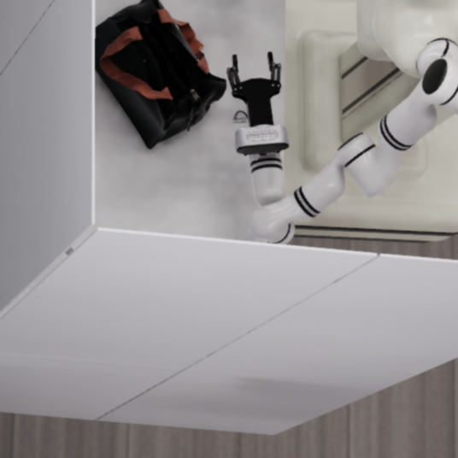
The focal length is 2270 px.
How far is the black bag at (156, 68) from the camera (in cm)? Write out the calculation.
Physical size ≈ 19.2 cm
Edge pixels: (114, 97), (198, 41)
Size in the image = √((198 - 114)² + (97 - 41)²) = 101 px
Depth = focal length × physical size / size in the image = 2270 × 19.2 / 101 = 431.5 cm
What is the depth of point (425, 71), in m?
3.91
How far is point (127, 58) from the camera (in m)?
4.16
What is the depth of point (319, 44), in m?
4.87
